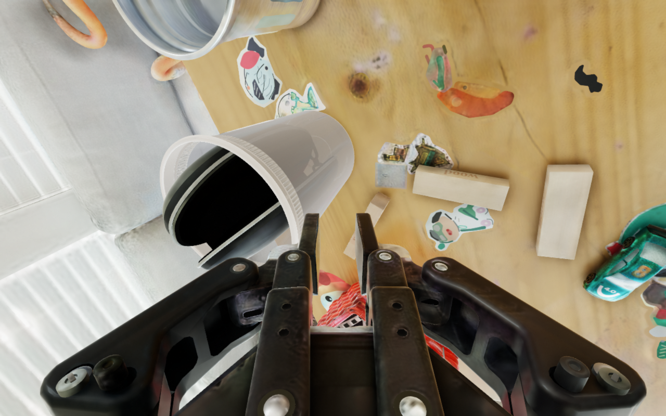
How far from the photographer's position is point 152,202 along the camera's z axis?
3.435 ft

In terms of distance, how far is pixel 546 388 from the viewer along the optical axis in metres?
0.065

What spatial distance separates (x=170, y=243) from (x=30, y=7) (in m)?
0.736

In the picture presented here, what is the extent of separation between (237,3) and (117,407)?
0.176 m

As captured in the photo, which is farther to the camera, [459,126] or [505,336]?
[459,126]

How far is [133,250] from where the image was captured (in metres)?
1.031

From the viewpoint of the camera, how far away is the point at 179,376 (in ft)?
0.293

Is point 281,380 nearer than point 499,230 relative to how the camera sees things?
Yes

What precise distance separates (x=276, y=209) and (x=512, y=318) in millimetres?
156

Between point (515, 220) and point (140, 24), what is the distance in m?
0.313

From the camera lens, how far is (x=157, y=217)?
1.092m

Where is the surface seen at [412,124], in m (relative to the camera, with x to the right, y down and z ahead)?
(0.068, -0.072, 0.266)

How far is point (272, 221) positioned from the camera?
208 millimetres

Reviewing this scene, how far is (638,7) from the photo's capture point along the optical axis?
7.06 inches

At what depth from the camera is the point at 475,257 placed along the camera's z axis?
0.301 metres

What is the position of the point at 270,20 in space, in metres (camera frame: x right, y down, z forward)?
(-0.042, -0.126, 0.207)

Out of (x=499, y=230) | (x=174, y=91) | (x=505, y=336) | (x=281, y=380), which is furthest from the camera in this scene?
(x=174, y=91)
